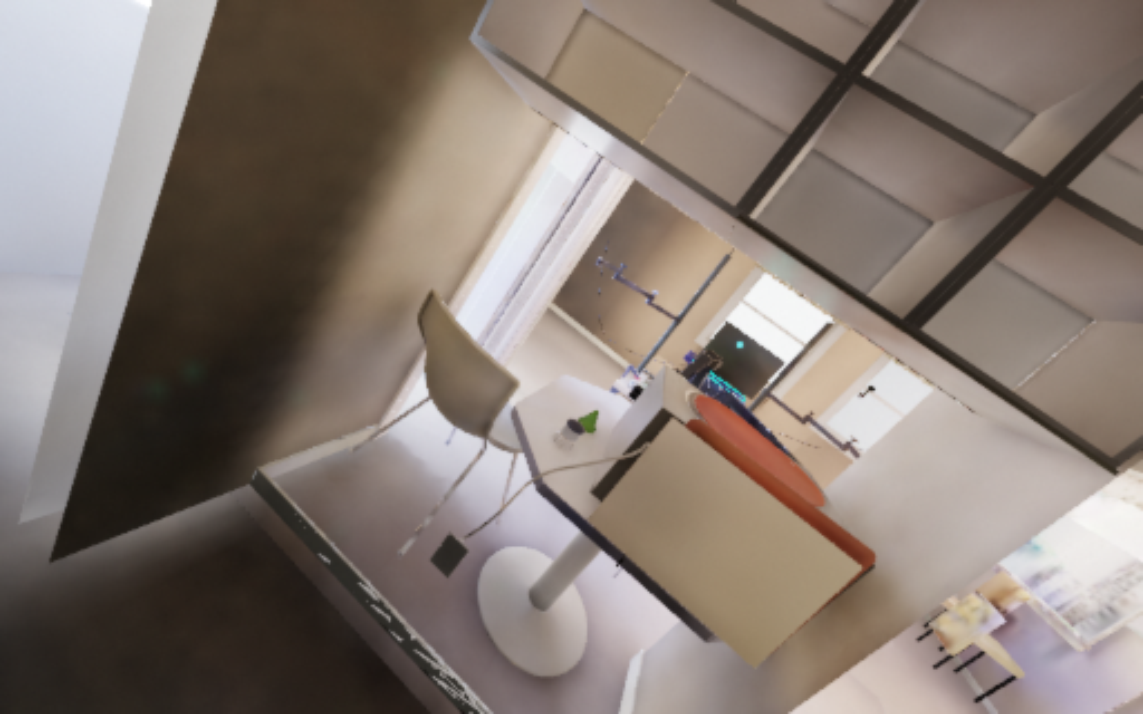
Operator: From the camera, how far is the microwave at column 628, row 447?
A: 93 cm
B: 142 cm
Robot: A
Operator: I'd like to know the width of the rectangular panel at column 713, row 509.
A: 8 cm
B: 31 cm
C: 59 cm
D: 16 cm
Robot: B
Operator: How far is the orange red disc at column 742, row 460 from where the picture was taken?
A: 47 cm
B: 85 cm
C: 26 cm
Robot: B
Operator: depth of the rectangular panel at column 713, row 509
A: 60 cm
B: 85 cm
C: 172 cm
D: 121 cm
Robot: B
